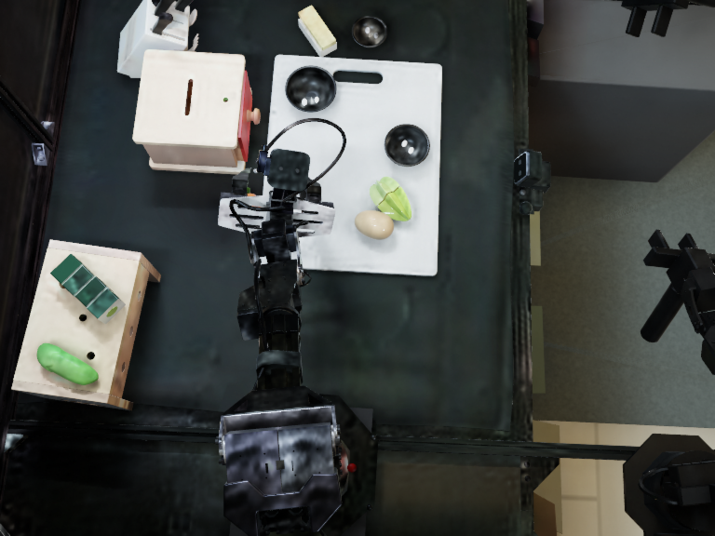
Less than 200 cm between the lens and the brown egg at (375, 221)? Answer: Yes.
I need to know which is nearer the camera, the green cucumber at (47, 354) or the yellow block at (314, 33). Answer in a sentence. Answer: The green cucumber is nearer the lens.
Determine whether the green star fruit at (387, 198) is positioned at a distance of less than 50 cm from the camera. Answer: No.
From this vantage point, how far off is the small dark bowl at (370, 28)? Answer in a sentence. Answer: Its depth is about 127.0 cm.
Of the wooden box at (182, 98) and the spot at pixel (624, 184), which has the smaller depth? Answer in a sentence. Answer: That would be the wooden box at (182, 98).
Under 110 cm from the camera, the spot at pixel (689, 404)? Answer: No.
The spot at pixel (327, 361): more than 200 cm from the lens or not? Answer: No.
